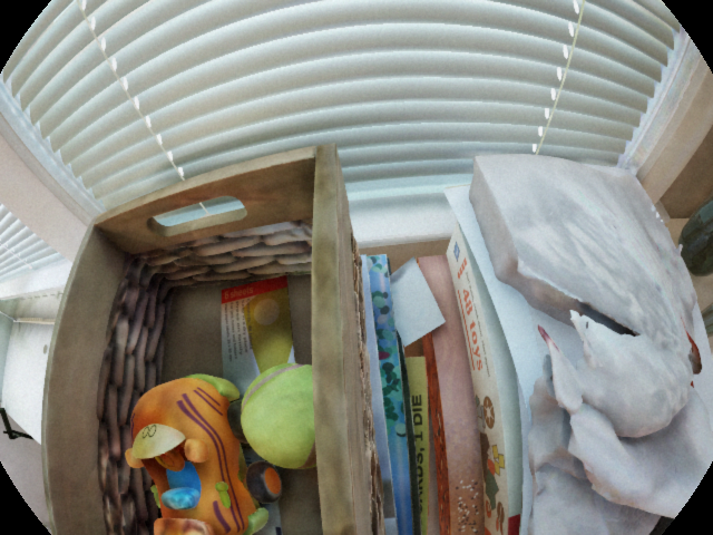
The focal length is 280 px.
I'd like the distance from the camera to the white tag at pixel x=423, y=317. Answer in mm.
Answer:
210 millimetres
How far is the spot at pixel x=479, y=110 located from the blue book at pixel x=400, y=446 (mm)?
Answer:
247 millimetres
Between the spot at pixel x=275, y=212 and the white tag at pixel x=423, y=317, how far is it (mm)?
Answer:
133 millimetres
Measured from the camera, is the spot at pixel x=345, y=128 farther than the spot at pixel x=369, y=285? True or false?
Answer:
False
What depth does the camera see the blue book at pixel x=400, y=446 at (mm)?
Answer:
162 millimetres
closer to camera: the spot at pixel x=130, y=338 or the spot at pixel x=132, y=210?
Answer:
The spot at pixel x=132, y=210
